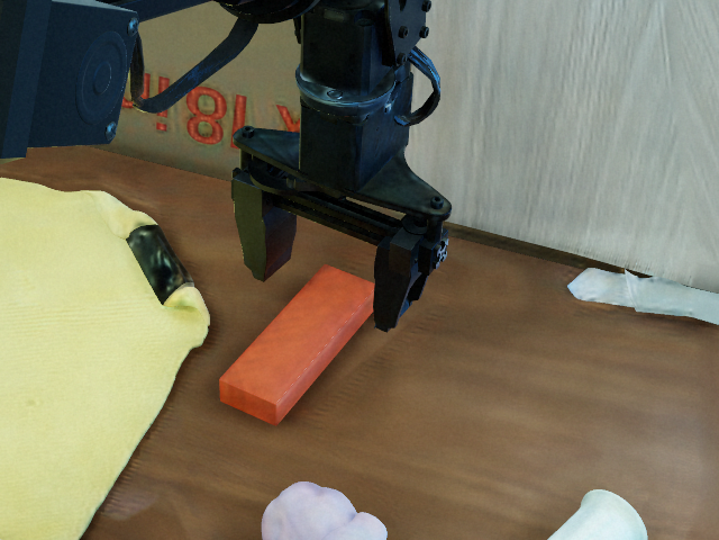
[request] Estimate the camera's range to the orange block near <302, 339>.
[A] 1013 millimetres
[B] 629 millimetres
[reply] B
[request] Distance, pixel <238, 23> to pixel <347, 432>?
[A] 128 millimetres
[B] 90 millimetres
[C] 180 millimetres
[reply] C
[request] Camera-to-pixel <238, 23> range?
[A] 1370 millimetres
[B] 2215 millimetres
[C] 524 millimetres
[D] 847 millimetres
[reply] C
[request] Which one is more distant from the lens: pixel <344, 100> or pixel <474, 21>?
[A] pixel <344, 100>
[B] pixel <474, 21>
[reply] B
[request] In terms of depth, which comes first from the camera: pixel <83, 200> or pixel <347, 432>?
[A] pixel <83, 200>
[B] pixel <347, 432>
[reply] B
